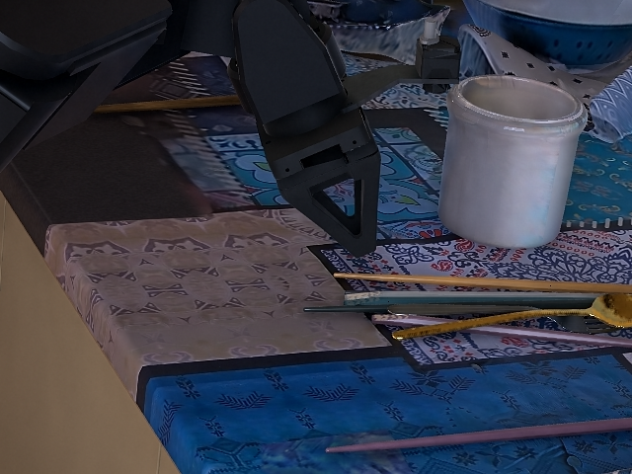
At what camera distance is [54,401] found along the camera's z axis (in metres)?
1.801

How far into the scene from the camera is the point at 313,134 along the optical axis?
1557 mm

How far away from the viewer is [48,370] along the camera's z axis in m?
1.811

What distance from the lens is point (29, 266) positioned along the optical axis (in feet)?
6.055

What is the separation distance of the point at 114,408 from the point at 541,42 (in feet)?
1.754

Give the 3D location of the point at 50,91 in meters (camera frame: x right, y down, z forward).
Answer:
(-0.137, -0.075, 1.290)

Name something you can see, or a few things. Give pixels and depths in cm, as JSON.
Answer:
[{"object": "gold spoon", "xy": [609, 310], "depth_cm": 161.1}, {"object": "pink chopstick", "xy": [547, 431], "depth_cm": 146.2}, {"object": "yellow chopstick", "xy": [590, 286], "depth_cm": 165.5}, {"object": "teal chopstick", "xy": [367, 300], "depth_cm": 159.6}, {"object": "white utensil cup", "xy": [487, 185], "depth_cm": 168.9}, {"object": "brown wooden chopstick", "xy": [108, 108], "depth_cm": 185.4}]

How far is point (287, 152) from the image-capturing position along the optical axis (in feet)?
5.080

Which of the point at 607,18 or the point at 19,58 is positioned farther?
the point at 607,18

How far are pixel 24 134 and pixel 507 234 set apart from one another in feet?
1.623

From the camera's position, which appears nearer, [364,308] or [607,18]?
[364,308]

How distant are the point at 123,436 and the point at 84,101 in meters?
0.335

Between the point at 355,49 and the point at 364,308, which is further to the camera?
the point at 355,49

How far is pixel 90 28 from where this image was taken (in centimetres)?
131.7

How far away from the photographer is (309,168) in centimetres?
156.7

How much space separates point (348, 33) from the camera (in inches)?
78.24

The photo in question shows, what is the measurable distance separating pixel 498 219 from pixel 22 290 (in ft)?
1.270

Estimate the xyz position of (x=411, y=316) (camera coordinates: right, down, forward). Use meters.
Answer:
(0.060, 0.050, 1.580)
